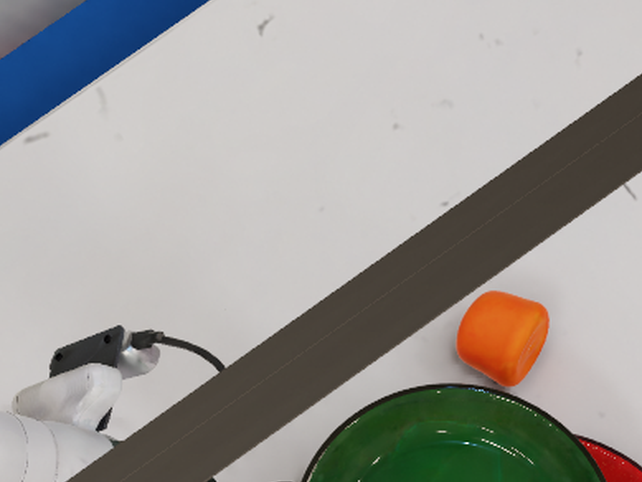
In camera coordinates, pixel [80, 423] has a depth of 4.11 m.
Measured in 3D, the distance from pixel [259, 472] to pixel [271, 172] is 0.23 m.
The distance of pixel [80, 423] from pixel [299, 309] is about 0.36 m.
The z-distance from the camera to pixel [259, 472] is 4.39 m.
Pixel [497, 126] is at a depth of 4.48 m.
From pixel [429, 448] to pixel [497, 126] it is 0.29 m.
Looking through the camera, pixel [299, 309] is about 4.44 m away.
